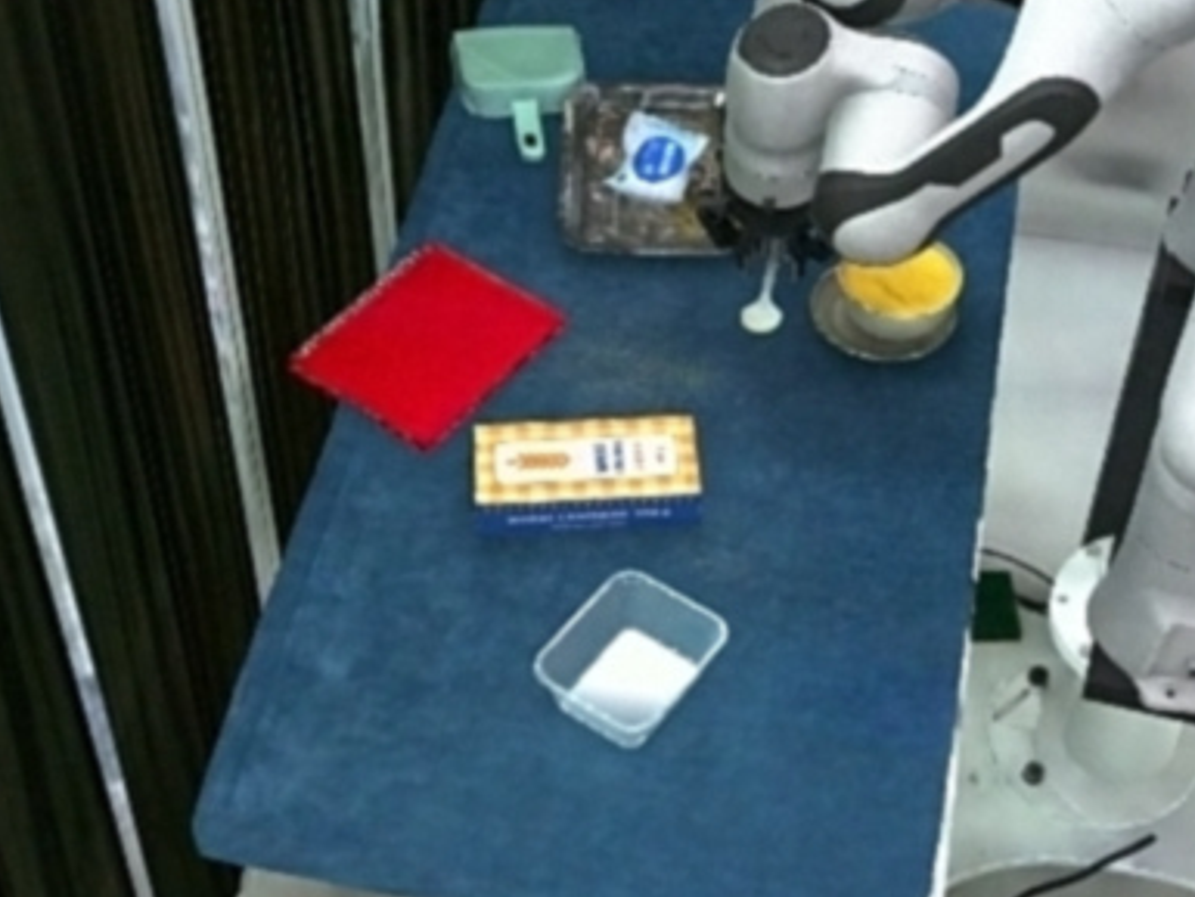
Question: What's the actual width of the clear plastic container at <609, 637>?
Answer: around 0.5 feet

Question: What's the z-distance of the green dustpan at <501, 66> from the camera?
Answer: around 8.4 feet

